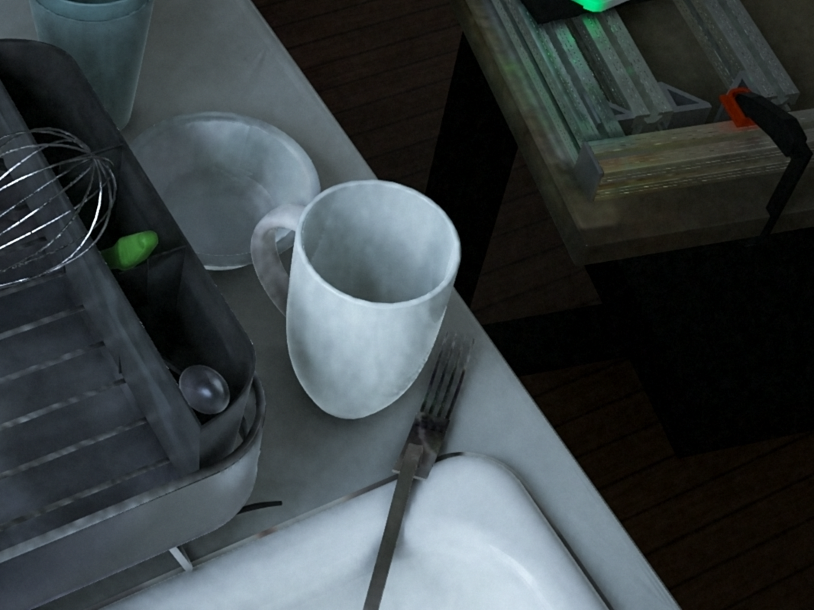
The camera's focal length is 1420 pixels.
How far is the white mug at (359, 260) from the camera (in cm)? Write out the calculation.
Actual span ≈ 13.1 cm
Edges: (331, 187), (409, 387)
Span in pixels = sqrt((409 - 331)^2 + (387 - 187)^2) = 215 px
Distance from the camera = focal length * actual span / span in pixels = 1420 * 13.1 / 215 = 86.5 cm
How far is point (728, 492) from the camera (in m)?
1.996
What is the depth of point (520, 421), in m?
0.930
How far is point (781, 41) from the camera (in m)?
1.384
